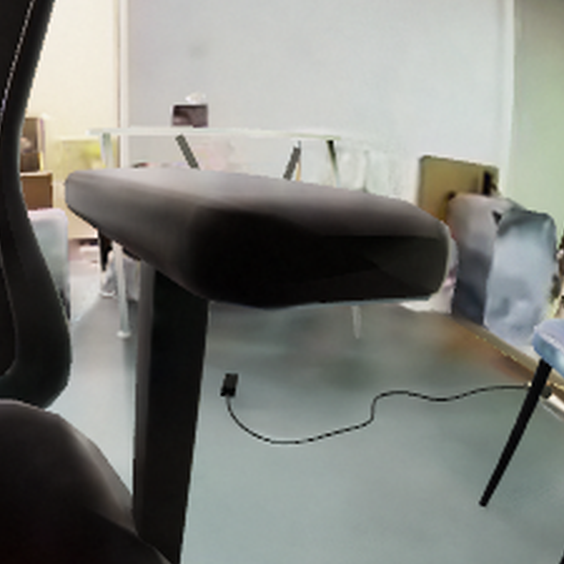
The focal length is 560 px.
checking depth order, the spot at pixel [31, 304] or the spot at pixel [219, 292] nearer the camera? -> the spot at pixel [219, 292]
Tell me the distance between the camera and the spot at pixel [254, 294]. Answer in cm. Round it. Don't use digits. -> thirteen centimetres
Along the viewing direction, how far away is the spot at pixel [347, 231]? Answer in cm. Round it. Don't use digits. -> thirteen centimetres
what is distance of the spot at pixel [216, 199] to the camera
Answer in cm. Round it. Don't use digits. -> fourteen centimetres
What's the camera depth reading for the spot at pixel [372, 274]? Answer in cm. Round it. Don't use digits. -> thirteen centimetres
